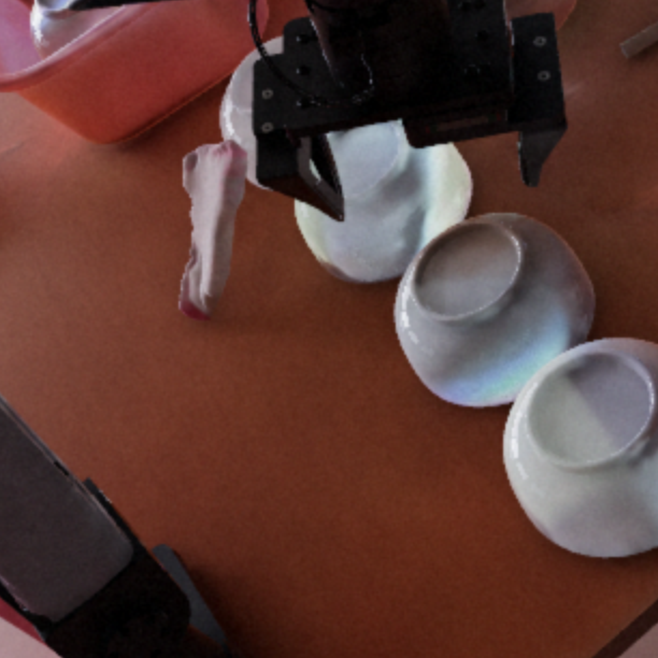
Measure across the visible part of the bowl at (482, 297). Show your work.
True size: about 11.0 cm
Edge pixels: (413, 368), (567, 243)
Size in the image = sqrt((567 - 413)^2 + (368 - 243)^2) = 198 px
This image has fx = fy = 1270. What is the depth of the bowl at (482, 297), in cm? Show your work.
Distance = focal length * true size / size in the image = 1270 * 11.0 / 198 = 70.6 cm
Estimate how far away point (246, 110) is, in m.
0.860
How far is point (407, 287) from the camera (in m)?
0.730
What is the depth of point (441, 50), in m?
0.546
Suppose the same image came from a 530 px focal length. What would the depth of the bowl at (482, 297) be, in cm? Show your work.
Distance = focal length * true size / size in the image = 530 * 11.0 / 198 = 29.4 cm
